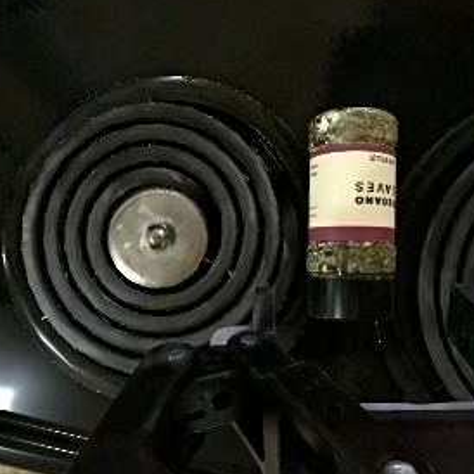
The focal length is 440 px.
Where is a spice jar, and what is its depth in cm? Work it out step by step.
Position in the image: (367, 201)
Endpoints: (350, 279), (353, 107)
Size in pixels = √((353 - 350)² + (279 - 107)²) = 172 px
Real size ≈ 8.1 cm
Depth = focal length × real size / size in pixels = 440 × 8.1 / 172 = 20.7 cm
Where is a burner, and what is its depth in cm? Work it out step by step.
Position in the image: (165, 224)
Endpoints: (29, 282), (276, 177)
Size in pixels = √((276 - 29)² + (282 - 177)²) = 268 px
Real size ≈ 14.4 cm
Depth = focal length × real size / size in pixels = 440 × 14.4 / 268 = 23.6 cm
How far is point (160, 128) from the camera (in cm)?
23.5
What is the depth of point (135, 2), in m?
0.253
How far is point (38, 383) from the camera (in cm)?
25.2
